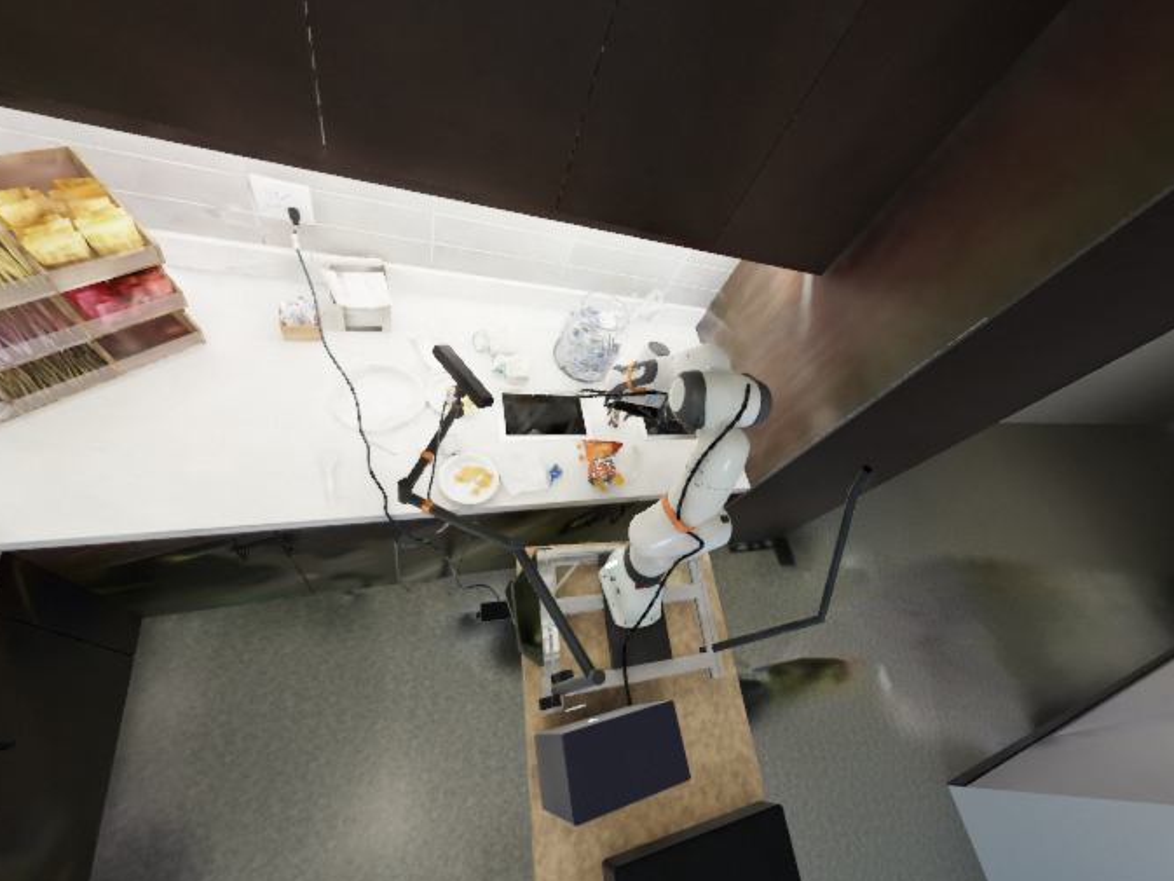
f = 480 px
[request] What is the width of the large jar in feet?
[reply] 0.7 feet
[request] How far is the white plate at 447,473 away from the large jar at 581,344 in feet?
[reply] 1.8 feet
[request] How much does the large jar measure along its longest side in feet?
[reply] 1.0 feet
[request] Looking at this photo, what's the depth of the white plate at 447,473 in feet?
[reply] 4.2 feet
